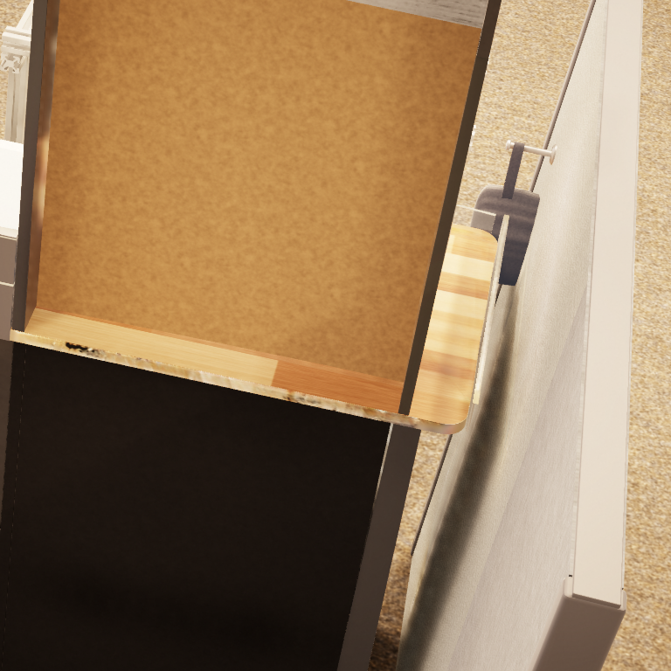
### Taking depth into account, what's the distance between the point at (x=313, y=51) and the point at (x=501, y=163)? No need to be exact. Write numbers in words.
one hundred forty-seven centimetres

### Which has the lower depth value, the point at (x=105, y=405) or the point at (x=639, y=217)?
the point at (x=105, y=405)

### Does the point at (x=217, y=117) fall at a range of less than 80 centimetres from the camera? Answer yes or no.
no

